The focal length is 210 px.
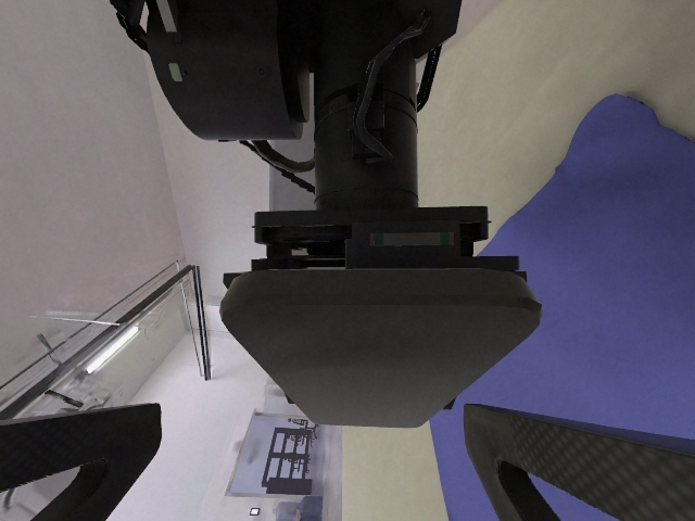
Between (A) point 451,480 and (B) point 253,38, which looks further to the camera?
(A) point 451,480

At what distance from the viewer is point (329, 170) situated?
100 millimetres

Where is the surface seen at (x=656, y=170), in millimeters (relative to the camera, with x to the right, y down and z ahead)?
(204, -59, 141)

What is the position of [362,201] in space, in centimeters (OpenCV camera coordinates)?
(0.6, -2.6, 9.3)

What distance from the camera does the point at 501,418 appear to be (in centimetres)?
4.9

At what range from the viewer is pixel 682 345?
0.117 metres

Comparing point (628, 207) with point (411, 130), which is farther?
point (628, 207)

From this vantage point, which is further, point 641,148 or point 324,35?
point 641,148

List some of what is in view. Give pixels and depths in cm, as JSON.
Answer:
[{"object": "dark grey slab", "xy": [354, 371], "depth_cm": 7.4}]

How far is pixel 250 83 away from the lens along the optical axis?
10.0 cm

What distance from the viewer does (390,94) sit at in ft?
0.311

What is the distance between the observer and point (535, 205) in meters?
0.222

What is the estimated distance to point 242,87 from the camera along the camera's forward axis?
0.101 m

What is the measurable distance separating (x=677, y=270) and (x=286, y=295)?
22.1 cm

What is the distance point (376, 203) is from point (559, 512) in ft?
0.888

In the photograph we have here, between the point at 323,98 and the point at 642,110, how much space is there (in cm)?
22.9

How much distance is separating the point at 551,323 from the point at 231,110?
0.289 meters

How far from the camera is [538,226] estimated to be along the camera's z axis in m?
0.212
